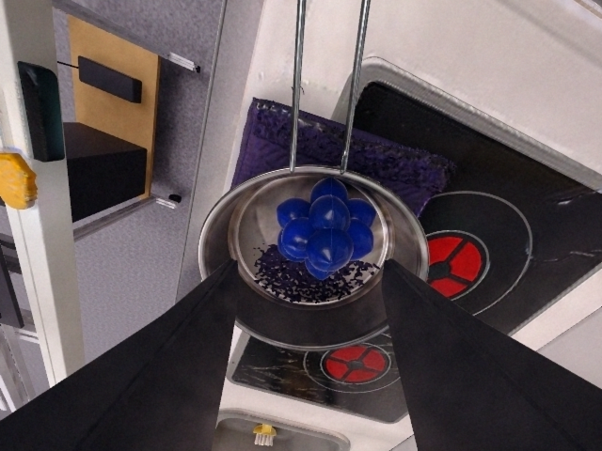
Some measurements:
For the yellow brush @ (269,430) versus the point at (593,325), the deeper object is the yellow brush @ (269,430).
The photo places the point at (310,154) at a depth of 9.5 cm.
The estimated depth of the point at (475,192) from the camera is 11.4 cm.
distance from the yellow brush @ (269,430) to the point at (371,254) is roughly 43.1 cm
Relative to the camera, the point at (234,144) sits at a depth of 11.2 cm.
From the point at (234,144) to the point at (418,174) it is 9.4 cm.
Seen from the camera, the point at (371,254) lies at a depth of 11.6 cm.
